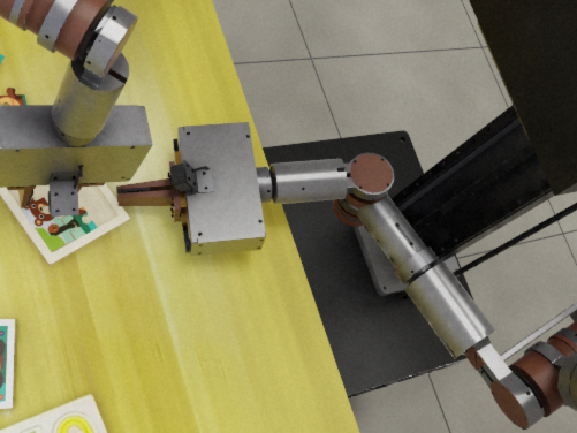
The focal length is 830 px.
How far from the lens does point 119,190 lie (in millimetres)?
927

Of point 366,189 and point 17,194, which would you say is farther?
point 366,189

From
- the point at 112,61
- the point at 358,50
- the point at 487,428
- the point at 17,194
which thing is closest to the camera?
the point at 112,61

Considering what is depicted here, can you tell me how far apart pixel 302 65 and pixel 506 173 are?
958 millimetres

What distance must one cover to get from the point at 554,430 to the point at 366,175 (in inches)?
51.70

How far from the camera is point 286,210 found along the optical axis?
1.496 m

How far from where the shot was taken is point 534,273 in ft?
7.225

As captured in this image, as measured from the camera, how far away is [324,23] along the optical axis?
2231mm

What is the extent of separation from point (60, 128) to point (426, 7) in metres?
1.872

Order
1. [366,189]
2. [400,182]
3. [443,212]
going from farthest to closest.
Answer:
[400,182] > [443,212] > [366,189]

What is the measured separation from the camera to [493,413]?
1.974 meters

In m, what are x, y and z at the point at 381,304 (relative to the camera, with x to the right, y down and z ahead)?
(0.168, 0.159, 1.504)

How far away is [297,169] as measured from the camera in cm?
95.8

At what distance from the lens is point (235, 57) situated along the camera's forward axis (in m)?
2.061

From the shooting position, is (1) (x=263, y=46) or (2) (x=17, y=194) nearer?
(2) (x=17, y=194)

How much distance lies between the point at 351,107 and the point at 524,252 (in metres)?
0.602

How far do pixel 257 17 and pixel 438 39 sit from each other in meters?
0.570

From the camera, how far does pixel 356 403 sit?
183.2 cm

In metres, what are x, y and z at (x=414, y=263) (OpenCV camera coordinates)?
(0.147, 0.055, 0.977)

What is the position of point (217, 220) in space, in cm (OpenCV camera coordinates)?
(-7.9, 0.4, 92.2)

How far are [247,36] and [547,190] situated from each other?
1113 millimetres

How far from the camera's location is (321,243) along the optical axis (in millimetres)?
1501

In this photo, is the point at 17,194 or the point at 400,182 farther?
the point at 400,182
